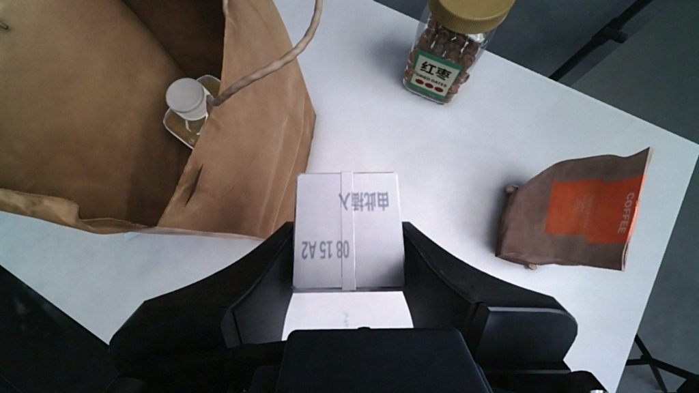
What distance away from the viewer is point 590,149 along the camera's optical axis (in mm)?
403

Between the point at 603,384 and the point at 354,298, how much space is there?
1.144ft

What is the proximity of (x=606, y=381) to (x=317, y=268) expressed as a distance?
1.591 feet

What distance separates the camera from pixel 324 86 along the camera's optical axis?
0.44 m

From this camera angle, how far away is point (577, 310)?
0.36m

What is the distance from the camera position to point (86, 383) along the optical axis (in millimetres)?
387

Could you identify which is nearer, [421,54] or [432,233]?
[421,54]

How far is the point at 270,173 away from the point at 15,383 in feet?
1.79

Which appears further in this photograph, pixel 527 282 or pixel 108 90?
pixel 527 282

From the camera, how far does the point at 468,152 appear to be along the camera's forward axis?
40.8cm

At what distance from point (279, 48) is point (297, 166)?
15.9 cm

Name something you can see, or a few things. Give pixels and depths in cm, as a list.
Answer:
- brown package [564, 233]: 27.3 cm
- clear jar [440, 78]: 36.9 cm

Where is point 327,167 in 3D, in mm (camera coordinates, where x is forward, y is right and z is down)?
(411, -35, -47)

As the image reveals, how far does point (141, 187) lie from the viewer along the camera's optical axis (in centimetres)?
30.3

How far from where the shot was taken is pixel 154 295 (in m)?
0.38

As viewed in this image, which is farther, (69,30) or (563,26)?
(563,26)

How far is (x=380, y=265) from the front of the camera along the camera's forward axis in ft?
0.31

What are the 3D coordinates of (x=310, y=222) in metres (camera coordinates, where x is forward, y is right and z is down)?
(0.099, -0.015, 0.010)
